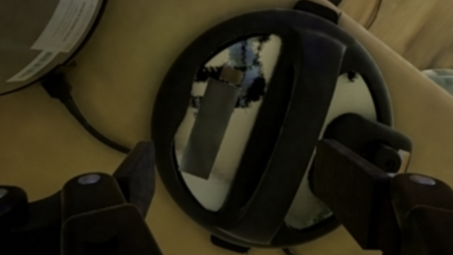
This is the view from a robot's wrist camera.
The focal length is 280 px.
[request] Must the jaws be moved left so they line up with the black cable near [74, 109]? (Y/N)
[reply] Y
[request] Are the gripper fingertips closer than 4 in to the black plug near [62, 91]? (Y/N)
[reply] N
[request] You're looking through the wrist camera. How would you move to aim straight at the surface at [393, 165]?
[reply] 6.3 in to the right, then 2.1 in down
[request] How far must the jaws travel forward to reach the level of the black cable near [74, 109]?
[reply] Roughly 6.5 in
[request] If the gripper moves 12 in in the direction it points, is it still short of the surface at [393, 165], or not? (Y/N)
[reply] N
